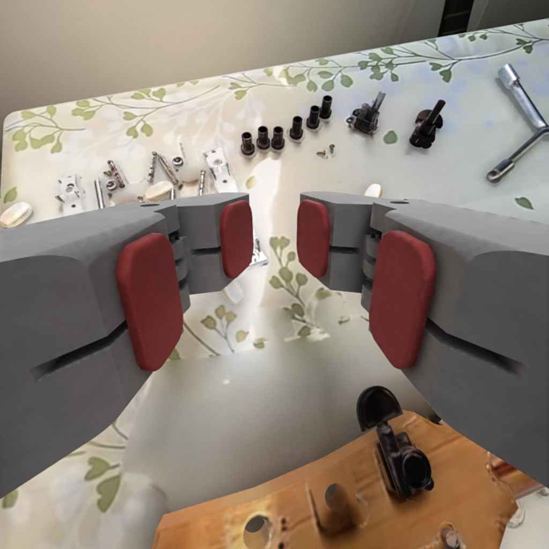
- distant one of the surface at x=378, y=450, the silver tuner plate seen at x=216, y=154: the silver tuner plate seen at x=216, y=154
- distant one of the black tuning peg seen at x=419, y=134, the surface at x=176, y=200: the black tuning peg seen at x=419, y=134
- distant one of the surface at x=421, y=482, the surface at x=73, y=192: the surface at x=73, y=192
- distant one of the surface at x=54, y=295, the surface at x=380, y=343: the surface at x=380, y=343
- the surface at x=387, y=342 observed depth: 6.7 centimeters
